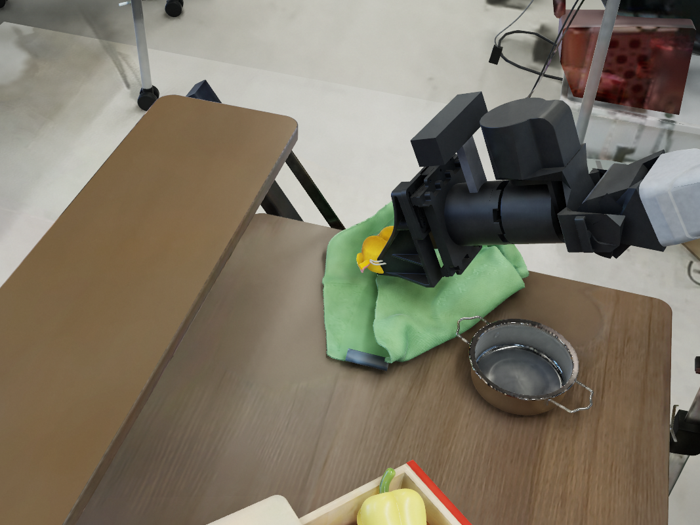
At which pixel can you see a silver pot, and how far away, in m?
(515, 363), 0.889 m

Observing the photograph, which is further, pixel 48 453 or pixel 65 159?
pixel 65 159

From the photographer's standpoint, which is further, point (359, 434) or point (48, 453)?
point (359, 434)

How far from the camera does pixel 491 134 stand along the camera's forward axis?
2.523 ft

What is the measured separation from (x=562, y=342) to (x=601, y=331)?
0.078 m

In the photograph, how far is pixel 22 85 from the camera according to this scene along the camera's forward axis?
8.271 ft

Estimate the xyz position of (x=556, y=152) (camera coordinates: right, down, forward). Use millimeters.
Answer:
(164, -87, 755)

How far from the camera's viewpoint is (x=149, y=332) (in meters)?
0.717

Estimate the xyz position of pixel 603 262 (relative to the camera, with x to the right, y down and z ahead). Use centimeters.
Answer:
(57.0, -0.1, 212.9)

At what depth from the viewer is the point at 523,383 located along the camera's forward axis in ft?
2.856

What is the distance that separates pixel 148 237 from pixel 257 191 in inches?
4.32

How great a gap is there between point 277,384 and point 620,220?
33.2 cm

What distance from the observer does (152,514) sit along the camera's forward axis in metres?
0.749

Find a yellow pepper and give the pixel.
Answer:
(382, 514)

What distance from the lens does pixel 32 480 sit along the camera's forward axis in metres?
0.614

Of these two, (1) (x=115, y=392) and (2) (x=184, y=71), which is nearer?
(1) (x=115, y=392)

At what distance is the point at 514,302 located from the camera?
0.954 m

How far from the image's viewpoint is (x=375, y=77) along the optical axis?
2.673 meters

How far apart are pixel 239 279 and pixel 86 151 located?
4.868 feet
